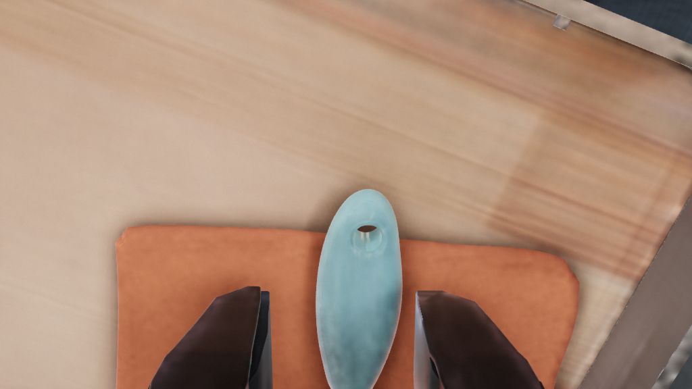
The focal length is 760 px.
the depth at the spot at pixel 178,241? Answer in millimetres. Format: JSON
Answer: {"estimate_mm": 174}
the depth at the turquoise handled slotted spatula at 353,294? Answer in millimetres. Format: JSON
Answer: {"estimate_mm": 165}
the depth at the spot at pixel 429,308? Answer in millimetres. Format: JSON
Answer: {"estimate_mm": 149}
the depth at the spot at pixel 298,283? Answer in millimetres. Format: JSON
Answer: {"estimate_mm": 178}
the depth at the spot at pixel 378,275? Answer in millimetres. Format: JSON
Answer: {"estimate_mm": 164}
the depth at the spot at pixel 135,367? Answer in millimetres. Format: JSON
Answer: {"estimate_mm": 182}
